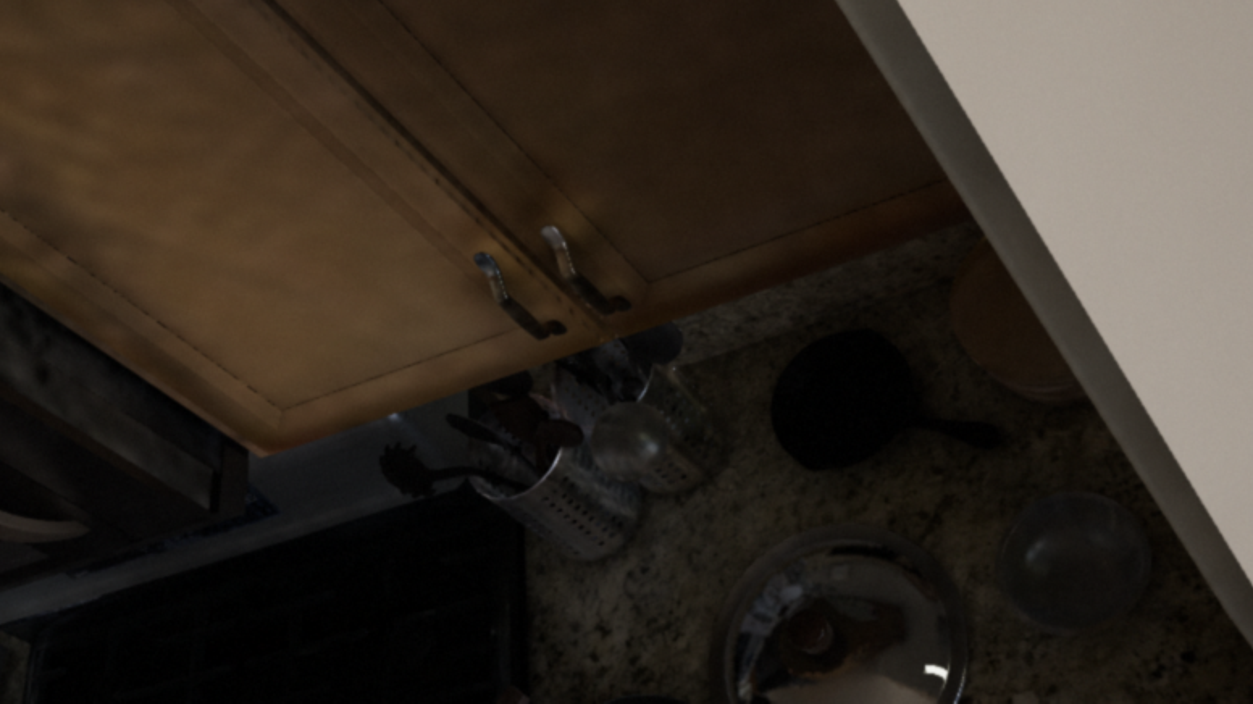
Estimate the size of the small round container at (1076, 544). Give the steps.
True span: about 13.7 cm
Edges: (1019, 618), (1127, 510)
Apparent span = sqrt((1127 - 1019)^2 + (618 - 510)^2) = 153 px
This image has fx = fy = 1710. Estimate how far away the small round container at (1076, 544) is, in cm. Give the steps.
Distance = focal length * true span / apparent span = 1710 * 13.7 / 153 = 153.1 cm
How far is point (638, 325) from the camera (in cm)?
135.0
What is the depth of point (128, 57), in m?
1.108
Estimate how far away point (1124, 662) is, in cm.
151.7
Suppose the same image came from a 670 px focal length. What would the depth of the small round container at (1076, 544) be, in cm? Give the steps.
Distance = focal length * true span / apparent span = 670 * 13.7 / 153 = 60.0 cm
